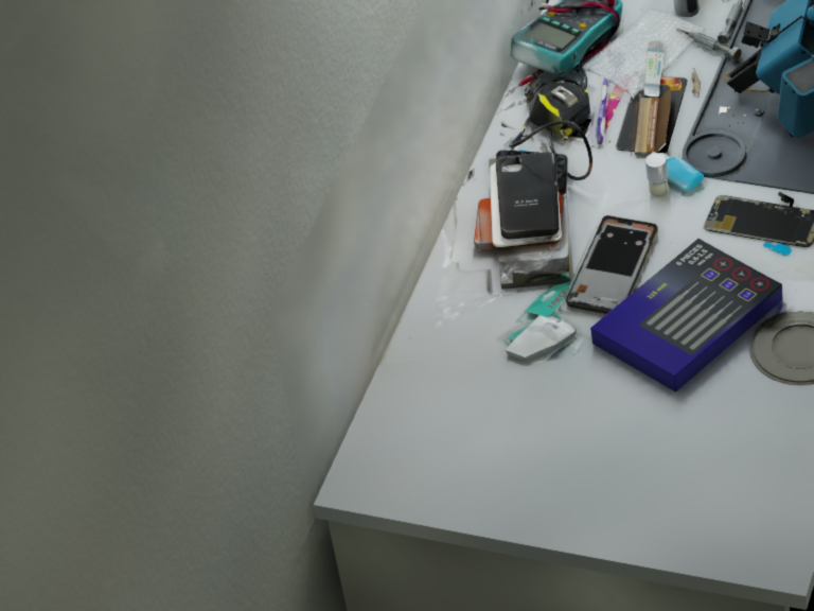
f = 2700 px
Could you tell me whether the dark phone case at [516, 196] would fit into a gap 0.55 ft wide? Yes.
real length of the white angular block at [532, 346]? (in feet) 0.3 ft.
